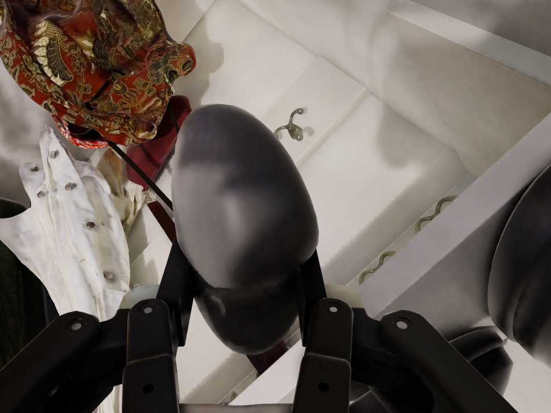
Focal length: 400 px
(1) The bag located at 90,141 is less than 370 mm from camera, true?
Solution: no
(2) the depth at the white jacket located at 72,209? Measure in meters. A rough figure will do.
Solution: Somewhere near 0.74 m.
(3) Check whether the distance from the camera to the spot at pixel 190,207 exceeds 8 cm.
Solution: yes
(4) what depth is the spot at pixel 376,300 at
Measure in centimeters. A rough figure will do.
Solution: It's roughly 21 cm from the lens.
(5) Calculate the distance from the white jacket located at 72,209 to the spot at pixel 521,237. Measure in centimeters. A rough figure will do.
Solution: Roughly 74 cm in a straight line.
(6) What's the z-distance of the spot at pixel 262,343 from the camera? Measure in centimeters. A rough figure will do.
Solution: 16 cm or so.
